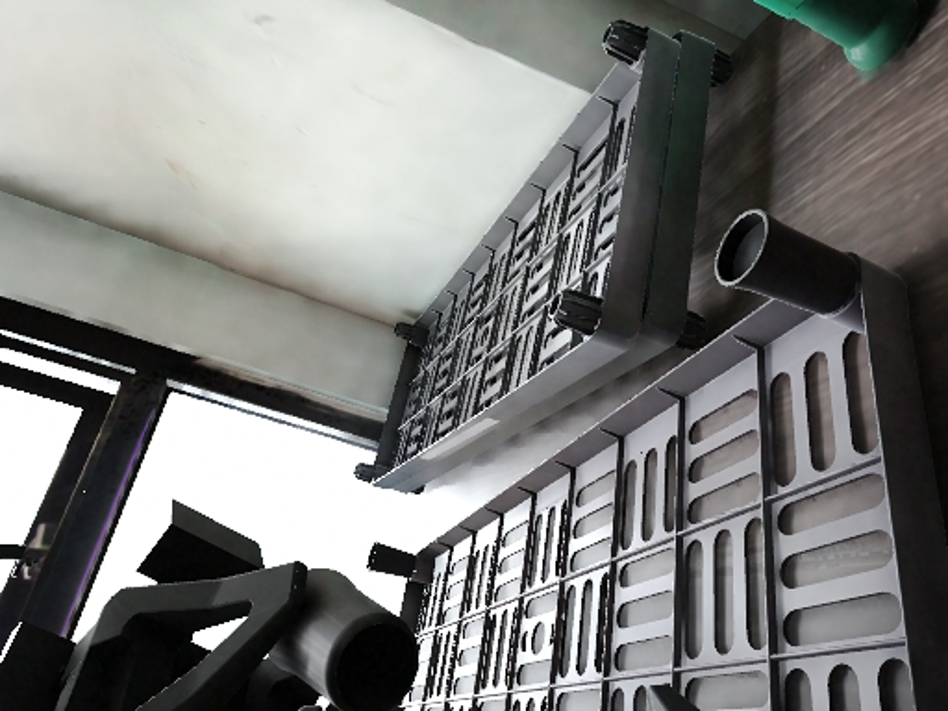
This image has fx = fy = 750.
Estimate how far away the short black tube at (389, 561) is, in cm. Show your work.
Real size ~ 4.7 cm
Edges: (368, 554), (414, 570)
Size in pixels = sqrt((414 - 368)**2 + (570 - 554)**2) = 49 px
Depth = focal length * real size / size in pixels = 750 * 4.7 / 49 = 71.9 cm
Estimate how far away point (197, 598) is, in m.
0.20
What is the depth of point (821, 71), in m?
0.35
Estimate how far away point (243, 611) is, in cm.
19.6
